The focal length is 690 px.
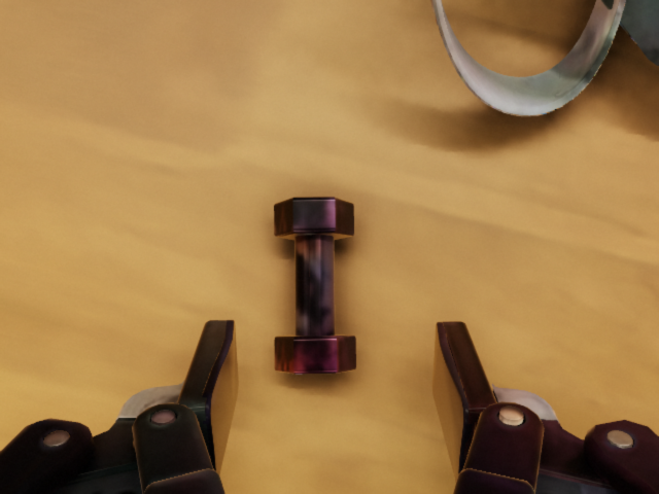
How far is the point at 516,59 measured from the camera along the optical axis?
21.3 cm

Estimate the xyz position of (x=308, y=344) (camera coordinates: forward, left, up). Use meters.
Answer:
(0.182, 0.006, -0.026)

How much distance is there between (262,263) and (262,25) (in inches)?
2.91

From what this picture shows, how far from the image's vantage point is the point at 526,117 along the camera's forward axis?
211mm

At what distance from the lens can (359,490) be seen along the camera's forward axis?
0.198 metres

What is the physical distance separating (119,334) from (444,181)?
0.351 feet

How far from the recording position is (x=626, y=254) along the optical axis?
20.8 cm

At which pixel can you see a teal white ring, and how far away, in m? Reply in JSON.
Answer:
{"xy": [545, 100], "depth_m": 0.198}

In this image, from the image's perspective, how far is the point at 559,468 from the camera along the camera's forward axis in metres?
0.124

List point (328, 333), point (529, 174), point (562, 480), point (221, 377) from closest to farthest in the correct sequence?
1. point (562, 480)
2. point (221, 377)
3. point (328, 333)
4. point (529, 174)

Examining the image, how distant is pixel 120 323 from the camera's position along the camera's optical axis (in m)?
0.201

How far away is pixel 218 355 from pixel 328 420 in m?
0.059

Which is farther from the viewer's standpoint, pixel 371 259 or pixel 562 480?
pixel 371 259

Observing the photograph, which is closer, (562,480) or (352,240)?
(562,480)

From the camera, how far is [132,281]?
0.203m

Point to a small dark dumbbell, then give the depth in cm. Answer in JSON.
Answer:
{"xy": [314, 301], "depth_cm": 18.7}

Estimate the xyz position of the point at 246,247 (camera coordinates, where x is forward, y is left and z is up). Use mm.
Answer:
(205, 25, 0)

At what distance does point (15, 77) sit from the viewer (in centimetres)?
20.8
